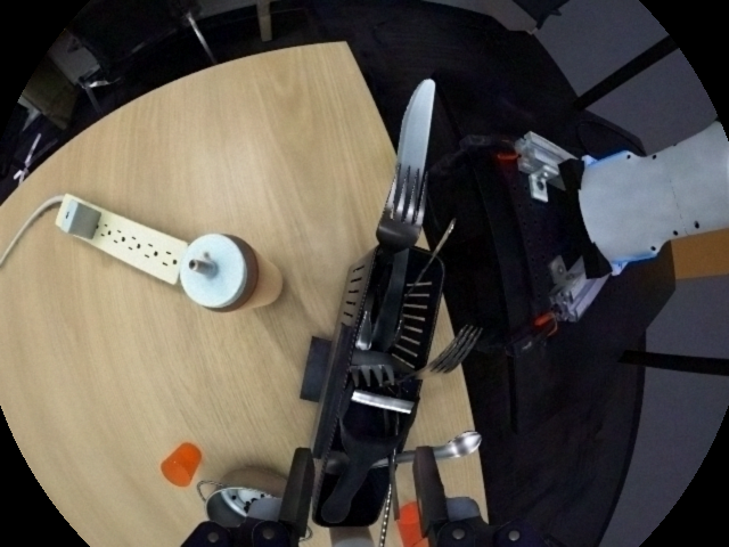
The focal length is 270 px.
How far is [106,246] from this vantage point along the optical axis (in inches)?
8.45

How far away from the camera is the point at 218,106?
0.278 meters

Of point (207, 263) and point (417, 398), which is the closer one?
point (207, 263)

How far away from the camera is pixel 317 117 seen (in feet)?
0.996

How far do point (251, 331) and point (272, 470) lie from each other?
184mm

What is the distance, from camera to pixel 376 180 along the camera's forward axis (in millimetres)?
312

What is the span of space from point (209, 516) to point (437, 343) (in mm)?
366

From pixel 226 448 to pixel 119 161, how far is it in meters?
0.418

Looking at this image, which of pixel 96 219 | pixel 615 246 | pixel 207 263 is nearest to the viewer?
pixel 207 263

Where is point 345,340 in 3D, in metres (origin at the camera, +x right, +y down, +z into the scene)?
(-0.014, 0.049, 0.193)

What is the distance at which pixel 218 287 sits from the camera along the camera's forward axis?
4.98 inches

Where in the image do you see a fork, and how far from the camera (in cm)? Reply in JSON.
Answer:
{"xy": [363, 370], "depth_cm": 13.9}

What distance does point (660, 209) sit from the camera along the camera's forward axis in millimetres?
160

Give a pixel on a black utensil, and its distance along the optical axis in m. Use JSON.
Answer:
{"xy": [340, 504], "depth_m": 0.154}

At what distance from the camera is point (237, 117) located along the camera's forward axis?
28.3 centimetres

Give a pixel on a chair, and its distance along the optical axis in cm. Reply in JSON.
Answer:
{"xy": [157, 80], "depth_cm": 87.8}

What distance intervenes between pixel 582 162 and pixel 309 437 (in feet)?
1.729

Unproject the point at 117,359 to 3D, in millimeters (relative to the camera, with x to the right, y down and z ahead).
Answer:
(-319, 111, 228)

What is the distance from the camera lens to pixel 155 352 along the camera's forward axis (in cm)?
24.3

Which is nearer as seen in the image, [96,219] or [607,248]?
[96,219]
